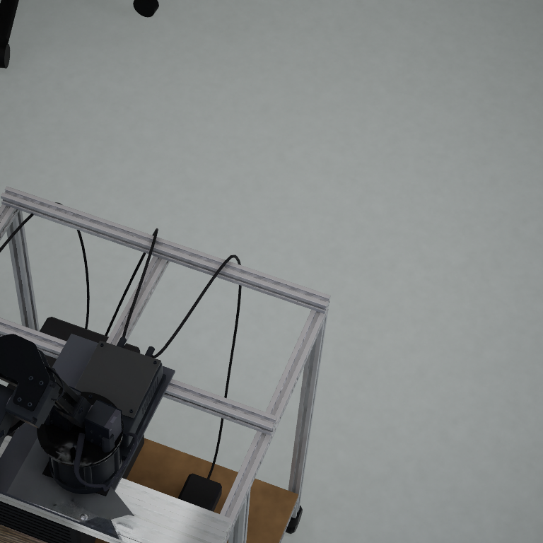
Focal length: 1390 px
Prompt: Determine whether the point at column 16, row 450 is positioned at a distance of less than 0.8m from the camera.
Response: no

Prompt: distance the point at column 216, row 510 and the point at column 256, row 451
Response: 0.56m

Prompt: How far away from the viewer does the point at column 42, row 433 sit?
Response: 1.68m

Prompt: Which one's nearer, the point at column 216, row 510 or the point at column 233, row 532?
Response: the point at column 233, row 532

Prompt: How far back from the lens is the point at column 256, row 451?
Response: 1.81m

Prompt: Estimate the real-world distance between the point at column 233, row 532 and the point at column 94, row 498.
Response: 0.23m

